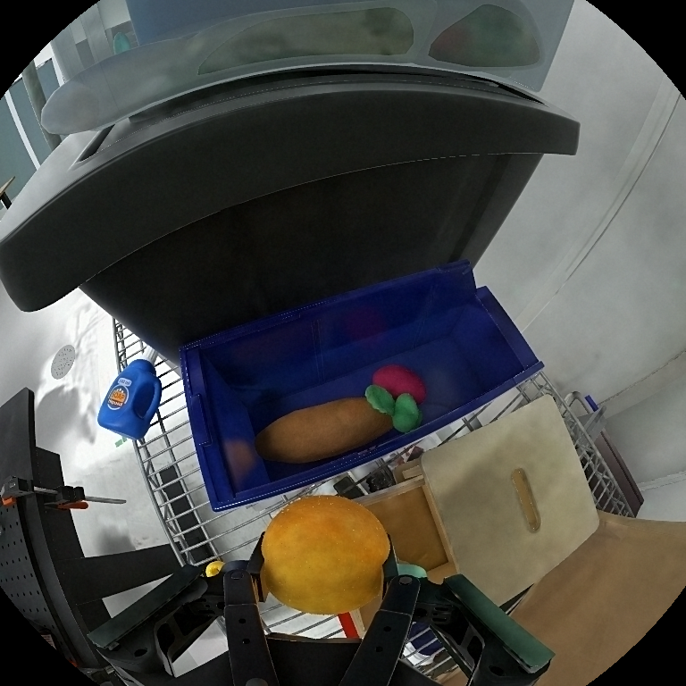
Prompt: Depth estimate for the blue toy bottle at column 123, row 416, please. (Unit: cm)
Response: 25.8 cm.

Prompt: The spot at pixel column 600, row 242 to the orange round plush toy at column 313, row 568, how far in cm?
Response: 89.7 cm.

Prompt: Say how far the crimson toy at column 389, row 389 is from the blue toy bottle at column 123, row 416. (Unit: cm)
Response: 30.2 cm.

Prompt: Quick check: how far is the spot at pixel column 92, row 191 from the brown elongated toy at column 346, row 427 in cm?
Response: 24.7 cm.

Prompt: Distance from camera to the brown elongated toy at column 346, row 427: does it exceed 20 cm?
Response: Yep.

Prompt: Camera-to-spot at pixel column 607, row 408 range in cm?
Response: 68.5 cm.

